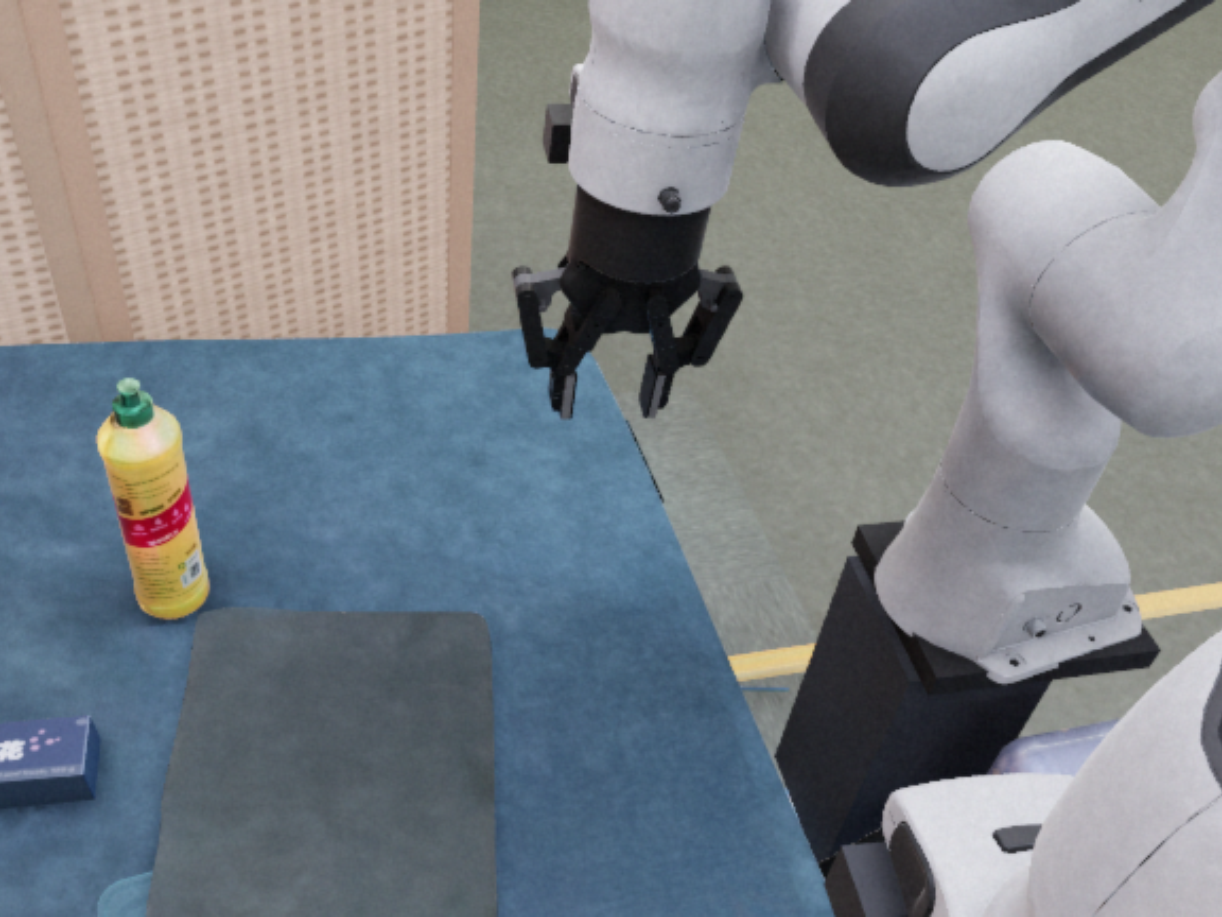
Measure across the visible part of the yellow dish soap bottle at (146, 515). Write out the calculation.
True size ≈ 5.6 cm
Edges: (119, 521), (192, 506)
Size in the image = √((192 − 119)² + (521 − 506)²) = 75 px
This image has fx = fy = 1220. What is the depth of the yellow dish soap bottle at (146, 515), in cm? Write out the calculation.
Depth = focal length × true size ÷ size in the image = 1220 × 5.6 ÷ 75 = 91.1 cm
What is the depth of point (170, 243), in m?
1.327
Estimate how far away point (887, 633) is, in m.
1.048
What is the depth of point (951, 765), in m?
1.128
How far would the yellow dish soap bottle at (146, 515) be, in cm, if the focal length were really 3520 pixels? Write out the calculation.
Depth = focal length × true size ÷ size in the image = 3520 × 5.6 ÷ 75 = 262.8 cm
